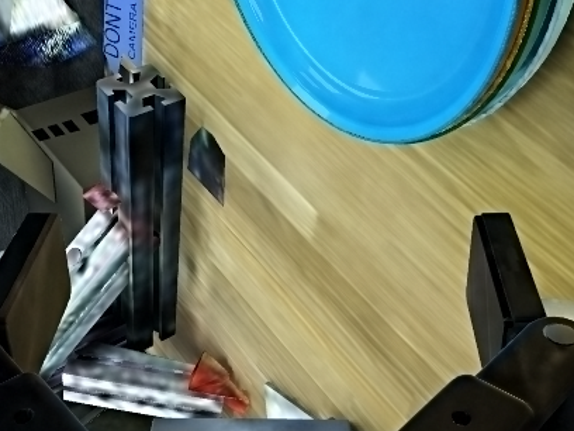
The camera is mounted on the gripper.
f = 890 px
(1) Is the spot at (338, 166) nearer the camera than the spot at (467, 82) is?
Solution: no
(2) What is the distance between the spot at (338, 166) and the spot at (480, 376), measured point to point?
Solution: around 34.0 centimeters
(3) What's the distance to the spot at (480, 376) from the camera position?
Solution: around 13.7 centimeters
